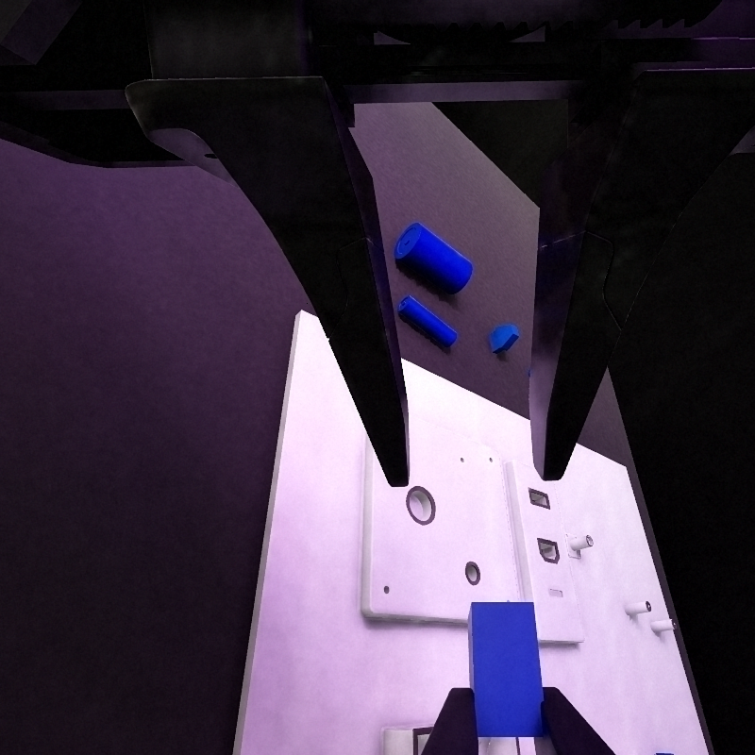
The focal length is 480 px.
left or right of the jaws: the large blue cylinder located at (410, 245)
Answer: left
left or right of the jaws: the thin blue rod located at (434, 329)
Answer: left
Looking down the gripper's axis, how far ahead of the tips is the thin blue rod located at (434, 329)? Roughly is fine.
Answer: roughly 11 inches
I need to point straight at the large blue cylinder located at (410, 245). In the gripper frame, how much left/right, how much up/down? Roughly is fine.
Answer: left by 1 inch, then up by 5 inches
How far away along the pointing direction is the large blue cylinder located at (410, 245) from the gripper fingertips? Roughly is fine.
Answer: roughly 12 inches
